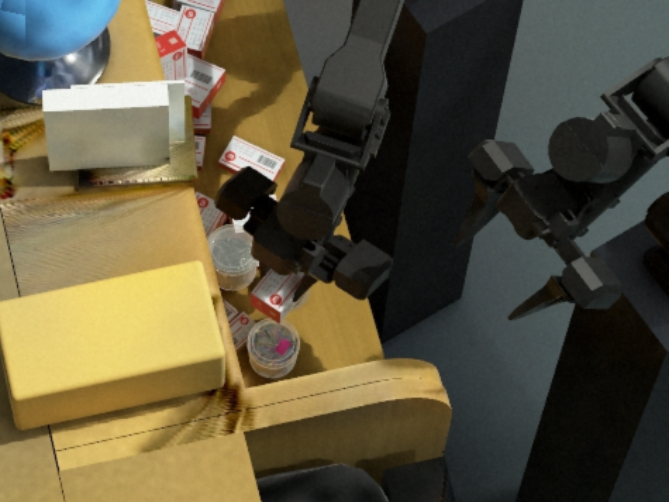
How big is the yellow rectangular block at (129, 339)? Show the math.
True size: about 19.8 cm
Opposite edges: (3, 367), (216, 321)
Size in pixels = sqrt((216 - 3)^2 + (367 - 321)^2) = 218 px
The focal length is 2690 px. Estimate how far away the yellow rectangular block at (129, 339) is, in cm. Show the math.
Depth = focal length * true size / size in pixels = 2690 * 19.8 / 218 = 244.3 cm
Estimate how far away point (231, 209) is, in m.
2.73
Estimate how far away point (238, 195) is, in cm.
272.7
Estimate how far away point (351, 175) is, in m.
2.65
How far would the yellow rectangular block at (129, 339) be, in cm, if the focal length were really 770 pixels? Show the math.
Depth = focal length * true size / size in pixels = 770 * 19.8 / 218 = 69.9 cm
